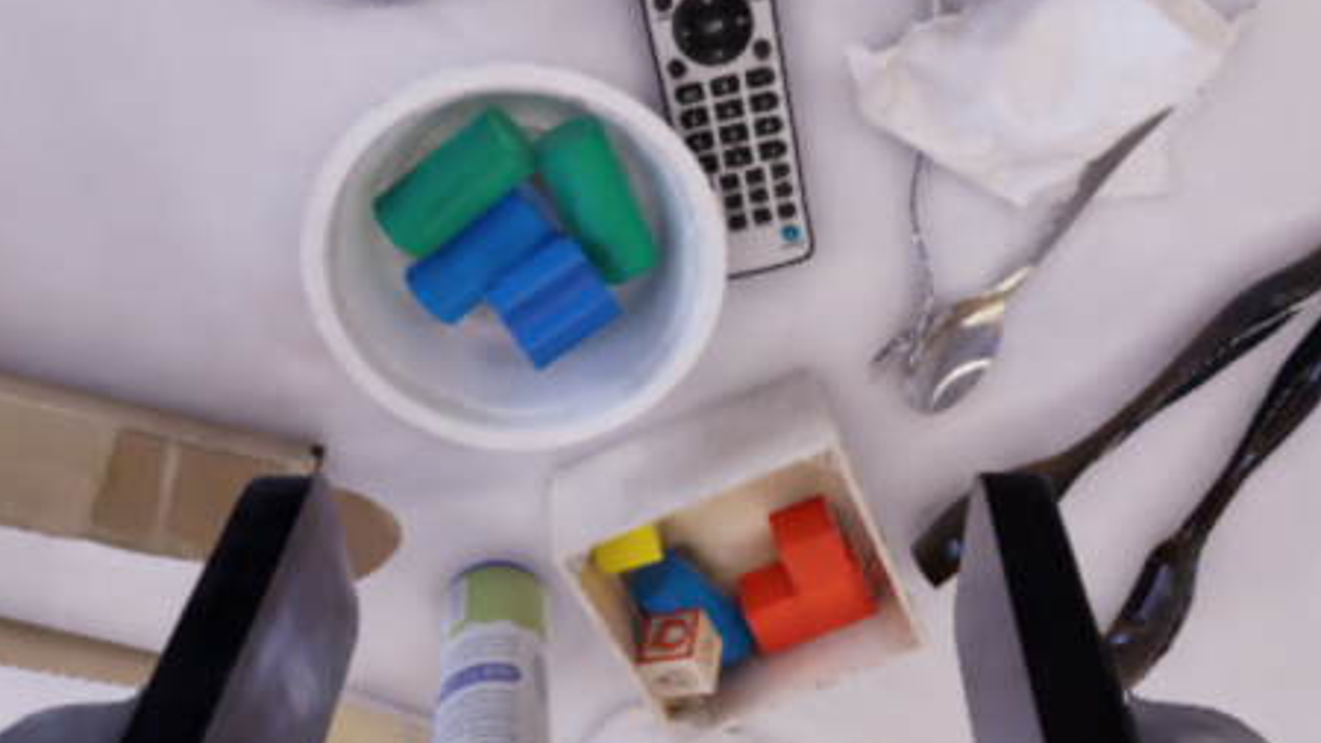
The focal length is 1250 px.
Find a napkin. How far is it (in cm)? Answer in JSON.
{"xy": [1025, 86], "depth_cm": 47.7}
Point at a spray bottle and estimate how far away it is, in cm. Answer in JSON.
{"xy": [512, 715], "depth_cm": 51.7}
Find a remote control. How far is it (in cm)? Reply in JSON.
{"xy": [714, 13], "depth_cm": 46.5}
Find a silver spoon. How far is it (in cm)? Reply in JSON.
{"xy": [976, 327], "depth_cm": 57.2}
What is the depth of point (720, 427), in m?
0.559
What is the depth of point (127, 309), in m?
0.517
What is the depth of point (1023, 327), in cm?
57.8
